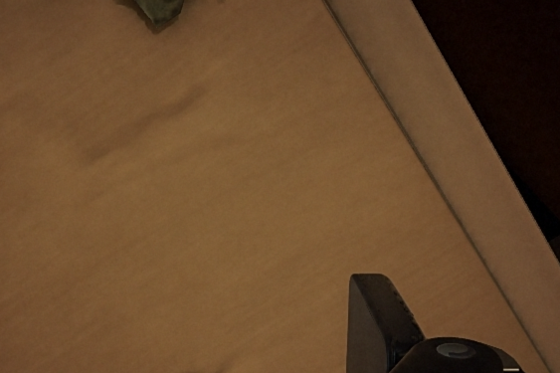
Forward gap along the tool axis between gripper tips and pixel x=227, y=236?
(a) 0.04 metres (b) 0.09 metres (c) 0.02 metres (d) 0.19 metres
(b)
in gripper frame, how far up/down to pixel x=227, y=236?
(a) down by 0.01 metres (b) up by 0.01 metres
(a)
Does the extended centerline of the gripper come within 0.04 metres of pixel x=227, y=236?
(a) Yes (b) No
(a)
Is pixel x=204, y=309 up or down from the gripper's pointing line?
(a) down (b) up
(a)
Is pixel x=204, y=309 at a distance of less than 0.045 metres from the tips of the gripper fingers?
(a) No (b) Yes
(a)
